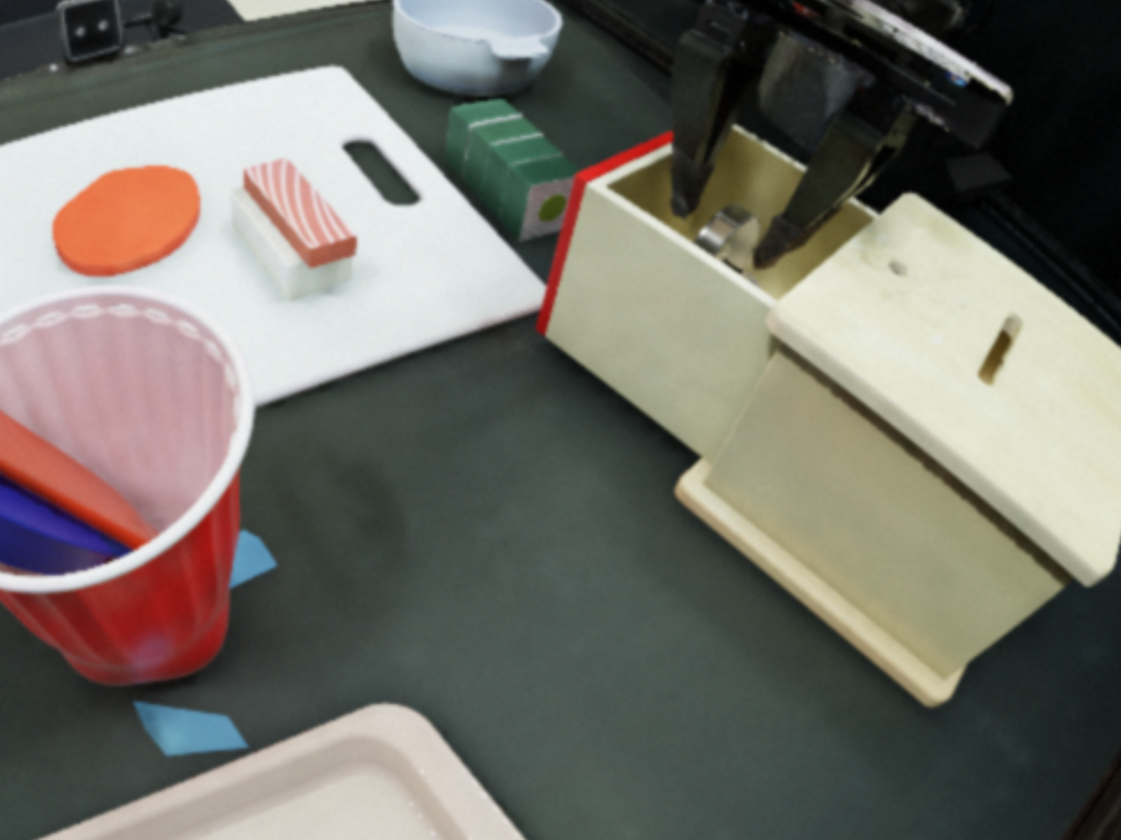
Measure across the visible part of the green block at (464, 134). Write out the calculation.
Physical size ≈ 4.8 cm
Endpoints: (444, 155), (500, 99)
Size in pixels = √((500 - 444)² + (155 - 99)²) = 79 px
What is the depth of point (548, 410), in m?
0.364
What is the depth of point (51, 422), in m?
0.228
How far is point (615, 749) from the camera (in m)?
0.269
